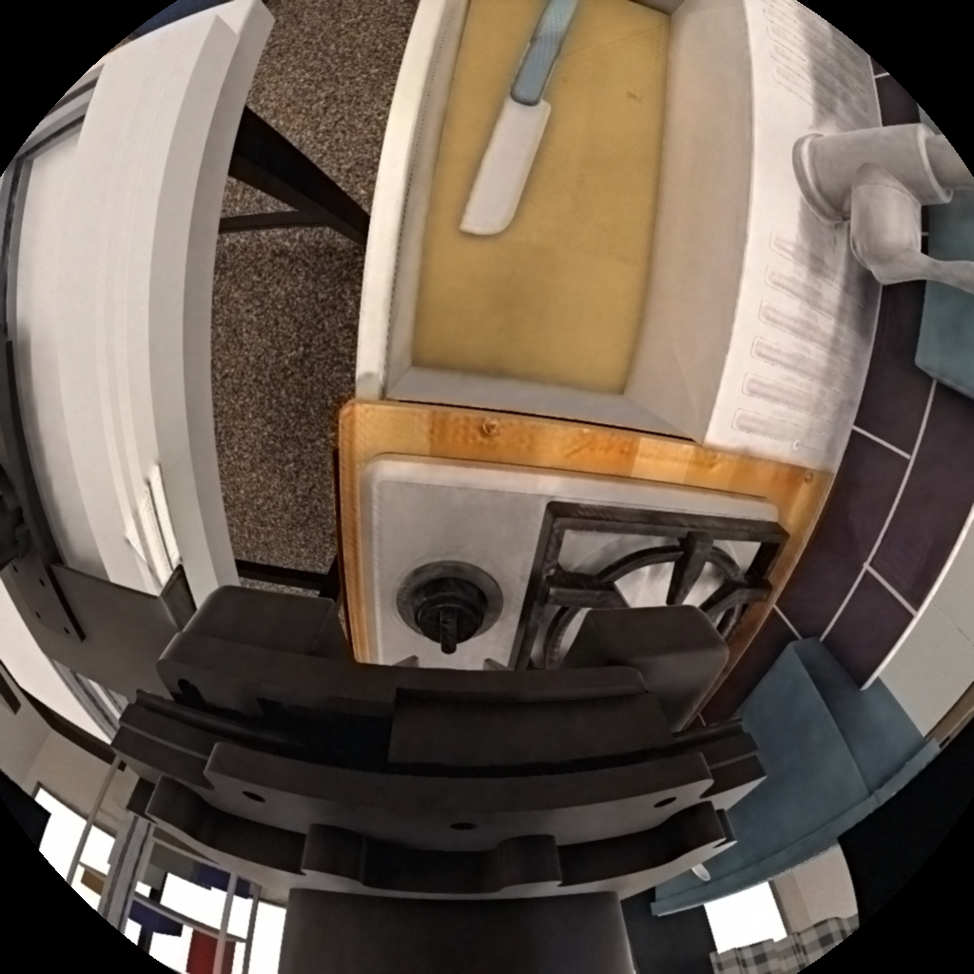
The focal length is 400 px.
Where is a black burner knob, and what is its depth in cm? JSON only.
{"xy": [454, 616], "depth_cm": 15.6}
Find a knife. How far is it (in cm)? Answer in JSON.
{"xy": [499, 189], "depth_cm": 19.0}
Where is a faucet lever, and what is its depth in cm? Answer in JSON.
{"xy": [877, 262], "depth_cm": 8.5}
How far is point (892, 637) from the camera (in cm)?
11.9
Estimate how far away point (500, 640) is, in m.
0.19
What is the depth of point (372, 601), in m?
0.18
